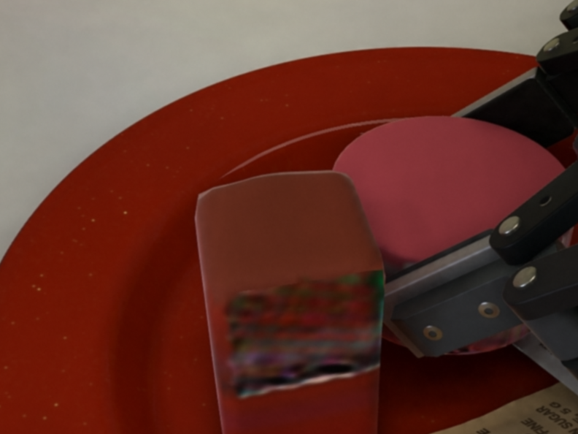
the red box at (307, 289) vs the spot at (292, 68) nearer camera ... the red box at (307, 289)
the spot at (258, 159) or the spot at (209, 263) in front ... the spot at (209, 263)
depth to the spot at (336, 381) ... 21.0 centimeters
